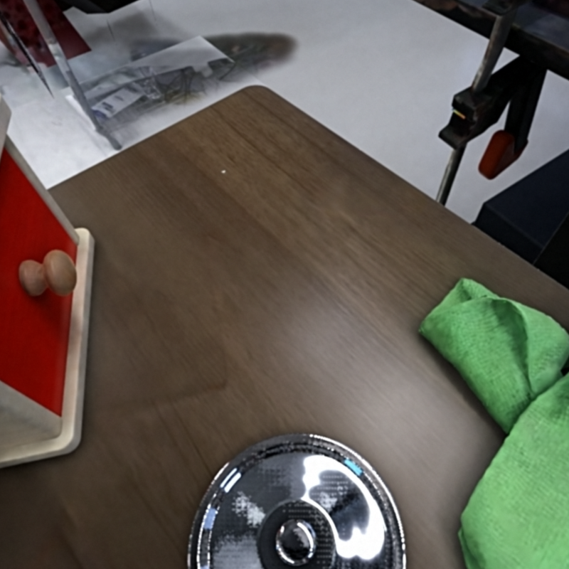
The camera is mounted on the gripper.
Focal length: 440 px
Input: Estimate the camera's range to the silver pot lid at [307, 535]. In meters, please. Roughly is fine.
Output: 0.19 m
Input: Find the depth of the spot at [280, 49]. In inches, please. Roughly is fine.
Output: 70 in
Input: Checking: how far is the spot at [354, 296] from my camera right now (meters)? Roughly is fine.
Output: 0.27 m
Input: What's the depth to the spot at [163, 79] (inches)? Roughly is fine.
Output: 67 in
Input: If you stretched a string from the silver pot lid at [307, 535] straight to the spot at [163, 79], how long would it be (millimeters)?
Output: 1819 mm
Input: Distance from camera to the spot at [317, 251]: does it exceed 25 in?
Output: No
